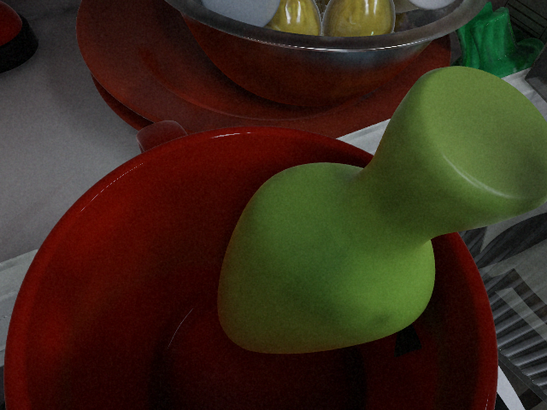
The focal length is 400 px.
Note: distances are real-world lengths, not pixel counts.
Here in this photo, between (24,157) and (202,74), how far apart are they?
0.424 ft

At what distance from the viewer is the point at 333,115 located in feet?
0.804

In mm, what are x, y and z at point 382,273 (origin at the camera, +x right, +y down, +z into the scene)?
(18, 12, 67)

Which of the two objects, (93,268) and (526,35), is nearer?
(93,268)

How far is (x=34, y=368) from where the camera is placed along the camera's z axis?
0.231 feet

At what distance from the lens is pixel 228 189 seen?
114 mm

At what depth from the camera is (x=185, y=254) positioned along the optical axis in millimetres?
131

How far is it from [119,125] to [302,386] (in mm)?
212

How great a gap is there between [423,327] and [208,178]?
6.5 centimetres

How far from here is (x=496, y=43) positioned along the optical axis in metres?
0.250

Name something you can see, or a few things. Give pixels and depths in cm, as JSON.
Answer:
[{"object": "round metal container", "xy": [249, 47], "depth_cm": 19.6}]

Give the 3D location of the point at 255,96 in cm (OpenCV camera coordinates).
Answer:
(-1.2, -7.5, 27.3)

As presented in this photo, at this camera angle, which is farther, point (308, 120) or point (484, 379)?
point (308, 120)

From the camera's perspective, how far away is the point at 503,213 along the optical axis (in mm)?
44

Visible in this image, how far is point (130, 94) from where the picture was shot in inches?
9.03

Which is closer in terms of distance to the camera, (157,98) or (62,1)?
(157,98)

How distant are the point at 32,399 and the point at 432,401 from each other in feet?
0.235

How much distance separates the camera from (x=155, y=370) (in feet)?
0.466
